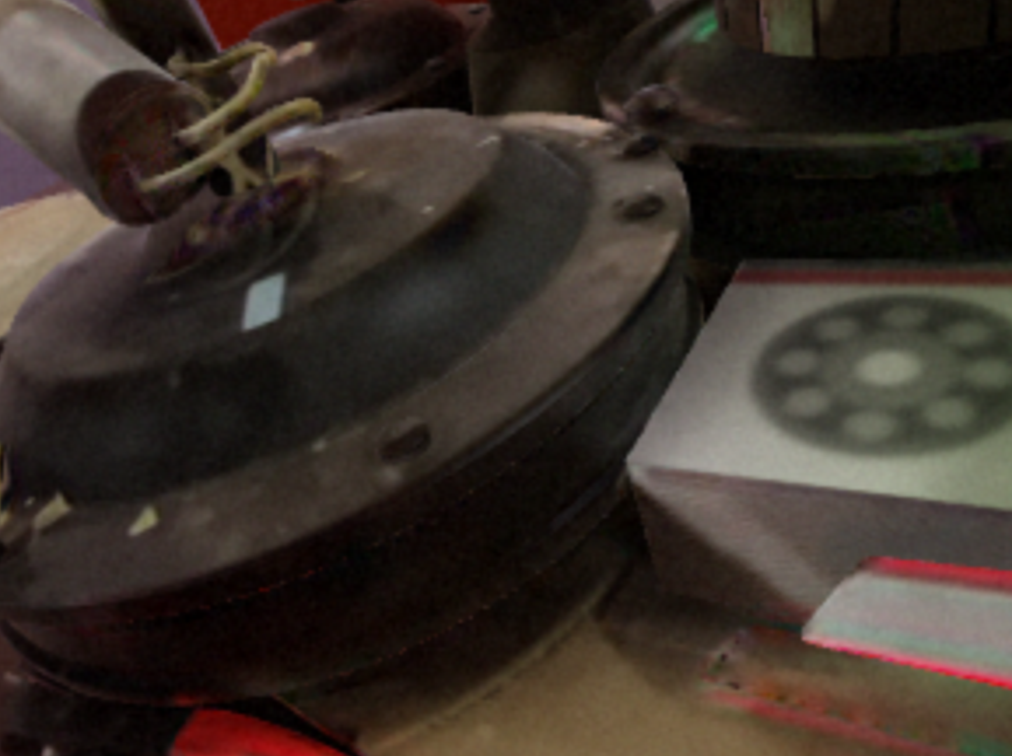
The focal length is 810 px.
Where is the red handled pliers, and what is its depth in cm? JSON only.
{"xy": [57, 743], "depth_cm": 16.8}
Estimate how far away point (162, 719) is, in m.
0.17
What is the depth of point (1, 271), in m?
0.26
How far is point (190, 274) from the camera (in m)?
0.16
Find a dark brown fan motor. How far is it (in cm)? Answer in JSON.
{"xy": [316, 320], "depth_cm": 13.9}
